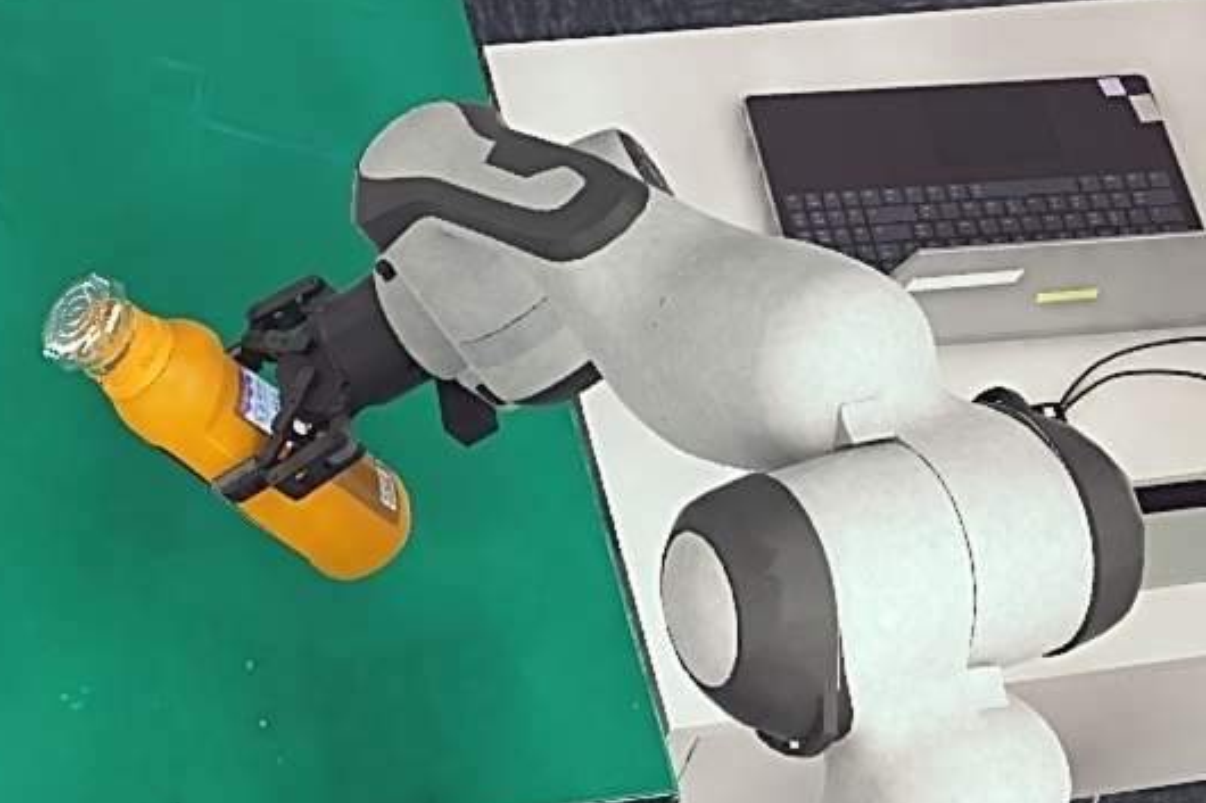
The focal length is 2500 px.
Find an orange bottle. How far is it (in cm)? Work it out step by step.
Position in the image: (180, 374)
Edges: (145, 440), (220, 341)
Size in the image = sqrt((220 - 145)^2 + (440 - 341)^2) = 124 px
Actual size ≈ 7.7 cm
Distance = focal length * actual size / size in the image = 2500 * 7.7 / 124 = 155.2 cm
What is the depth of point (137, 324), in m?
1.498
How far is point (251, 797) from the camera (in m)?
1.717
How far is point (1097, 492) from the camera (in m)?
1.071
